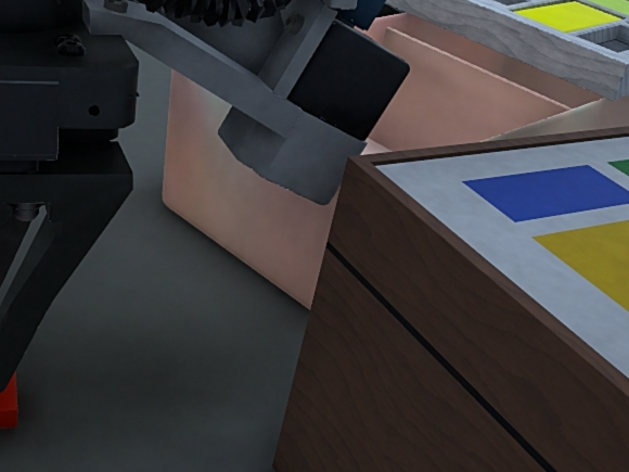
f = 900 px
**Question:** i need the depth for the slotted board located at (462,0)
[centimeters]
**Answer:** Somewhere near 44.2 centimeters.

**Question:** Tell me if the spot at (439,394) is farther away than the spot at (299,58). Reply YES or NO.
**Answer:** NO

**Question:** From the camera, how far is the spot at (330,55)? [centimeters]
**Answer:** The camera is 23.8 centimeters from the spot at (330,55).

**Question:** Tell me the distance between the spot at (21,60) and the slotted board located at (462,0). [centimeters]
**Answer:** Close to 30.3 centimeters.

